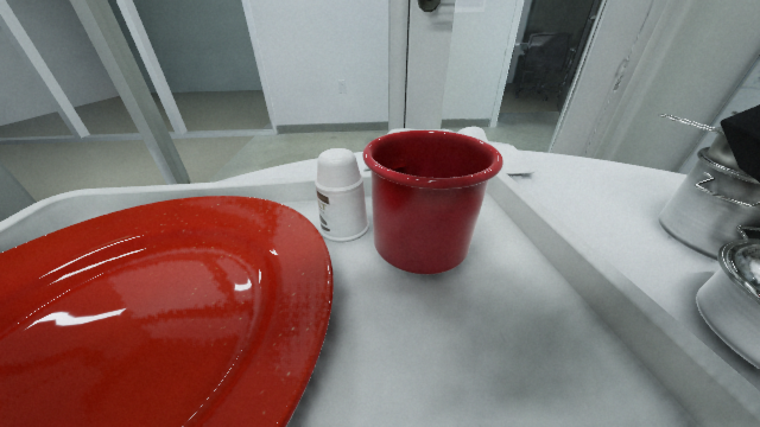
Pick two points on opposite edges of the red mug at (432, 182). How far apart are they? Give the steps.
True size ≈ 11.2 cm
Edges: (432, 130), (432, 273)
Apparent size = 273 − 130 = 143 px
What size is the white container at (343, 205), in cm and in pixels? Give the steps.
True size ≈ 7.7 cm
Edges: (336, 148), (345, 241)
Apparent size = √((345 − 336)² + (241 − 148)²) = 93 px
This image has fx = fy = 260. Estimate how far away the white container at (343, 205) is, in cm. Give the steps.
Depth = focal length × true size ÷ apparent size = 260 × 7.7 ÷ 93 = 21.5 cm
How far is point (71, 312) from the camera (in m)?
0.169
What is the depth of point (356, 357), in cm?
14.4
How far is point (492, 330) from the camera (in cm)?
15.7
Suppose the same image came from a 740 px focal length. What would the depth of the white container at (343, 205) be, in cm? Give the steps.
Depth = focal length × true size ÷ apparent size = 740 × 7.7 ÷ 93 = 61.3 cm
